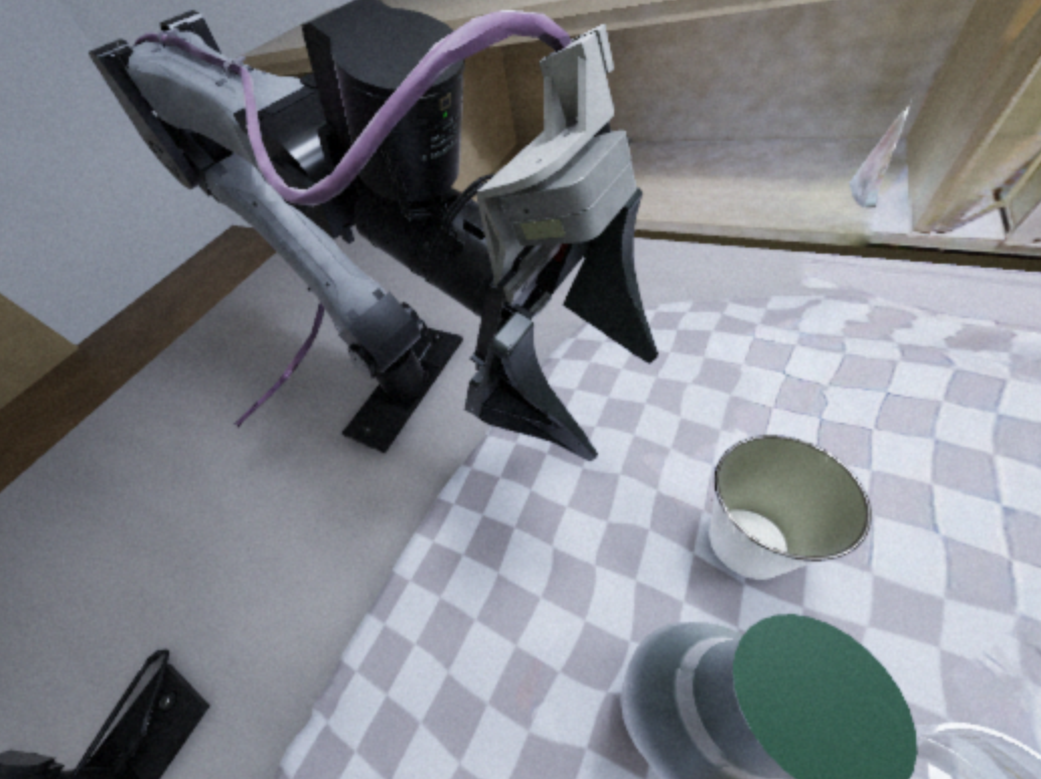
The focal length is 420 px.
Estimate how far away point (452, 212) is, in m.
0.208
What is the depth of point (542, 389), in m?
0.221
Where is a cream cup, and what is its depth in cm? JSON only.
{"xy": [788, 482], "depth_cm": 30.7}
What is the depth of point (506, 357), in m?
0.183
